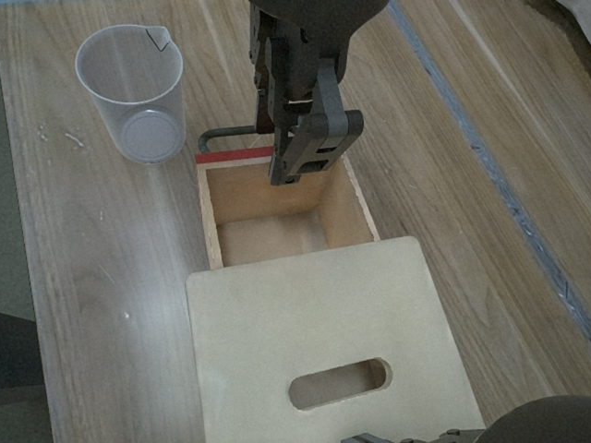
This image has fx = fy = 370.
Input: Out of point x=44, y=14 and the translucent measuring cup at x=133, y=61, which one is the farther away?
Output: Point x=44, y=14 is more distant.
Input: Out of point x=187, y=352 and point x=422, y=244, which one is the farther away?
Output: Point x=422, y=244 is more distant.
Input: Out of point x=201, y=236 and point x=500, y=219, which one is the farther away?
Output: Point x=500, y=219 is more distant.
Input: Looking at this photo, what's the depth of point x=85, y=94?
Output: About 35.6 cm from the camera.
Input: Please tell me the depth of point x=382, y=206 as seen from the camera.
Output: Approximately 37.8 cm.
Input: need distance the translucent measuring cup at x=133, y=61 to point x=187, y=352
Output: Around 24.7 cm, point to point.
